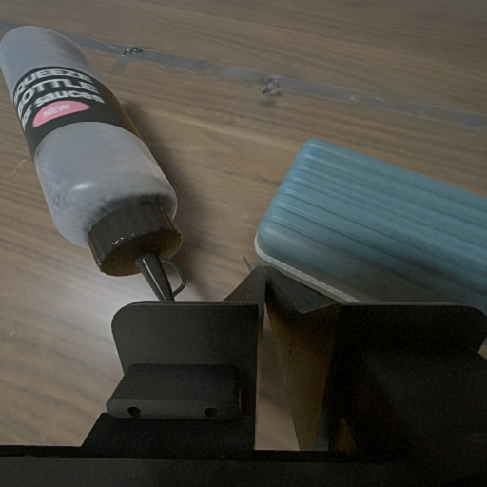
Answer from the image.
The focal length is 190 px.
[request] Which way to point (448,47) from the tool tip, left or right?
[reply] Right, judging by the image.
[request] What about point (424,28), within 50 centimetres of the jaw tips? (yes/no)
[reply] yes
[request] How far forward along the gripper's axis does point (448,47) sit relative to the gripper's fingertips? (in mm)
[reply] Approx. 177 millimetres.
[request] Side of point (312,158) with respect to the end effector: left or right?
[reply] Right for point (312,158).
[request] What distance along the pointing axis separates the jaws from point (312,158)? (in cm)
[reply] 1.5 centimetres more.
